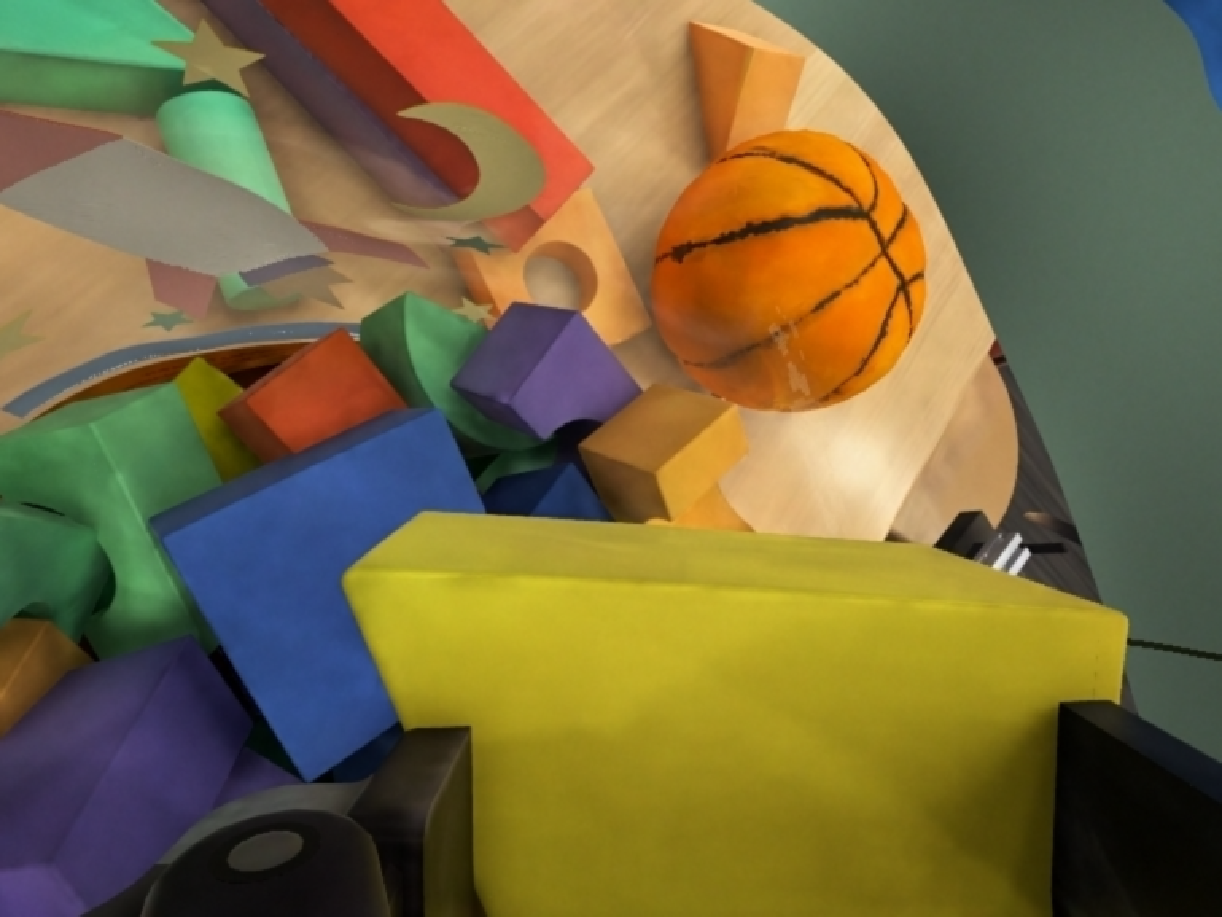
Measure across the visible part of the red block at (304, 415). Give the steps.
Real span ≈ 4.9 cm
Edges: (254, 452), (374, 364)
Span in the image = √((374 - 254)² + (452 - 364)²) = 149 px
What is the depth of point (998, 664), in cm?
6.8
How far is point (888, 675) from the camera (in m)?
0.066
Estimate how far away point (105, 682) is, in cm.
17.9
